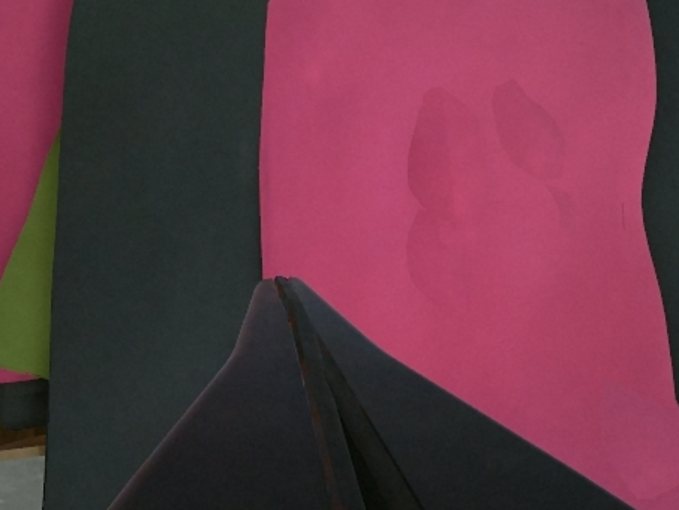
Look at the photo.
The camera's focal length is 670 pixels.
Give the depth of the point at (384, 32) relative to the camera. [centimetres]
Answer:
Approximately 19.9 centimetres
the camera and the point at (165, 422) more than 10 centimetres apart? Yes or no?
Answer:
Yes
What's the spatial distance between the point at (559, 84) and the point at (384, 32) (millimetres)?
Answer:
Approximately 50 millimetres
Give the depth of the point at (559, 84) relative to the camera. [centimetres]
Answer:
Approximately 19.8 centimetres
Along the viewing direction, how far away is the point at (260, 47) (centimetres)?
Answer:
Approximately 20.0 centimetres
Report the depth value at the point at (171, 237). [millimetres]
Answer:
Approximately 194 millimetres
